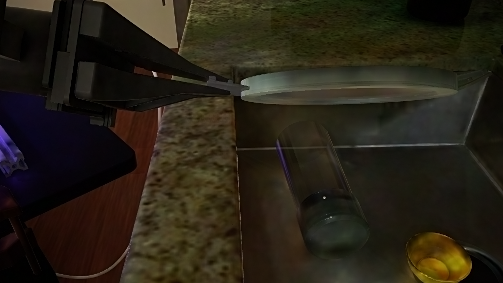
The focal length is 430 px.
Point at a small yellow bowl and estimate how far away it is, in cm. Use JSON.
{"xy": [432, 267], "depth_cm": 49.2}
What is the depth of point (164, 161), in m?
0.427
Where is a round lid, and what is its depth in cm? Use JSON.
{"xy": [341, 80], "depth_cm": 25.4}
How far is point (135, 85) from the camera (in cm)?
27.2
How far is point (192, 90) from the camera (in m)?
0.302
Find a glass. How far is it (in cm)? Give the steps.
Position in the image: (323, 200)
Endpoints: (293, 201), (346, 178)
Span in the image = sqrt((346 - 293)^2 + (201 - 178)^2) = 58 px
True span: about 7.2 cm
Depth = focal length * true span / span in the image = 430 * 7.2 / 58 = 53.4 cm
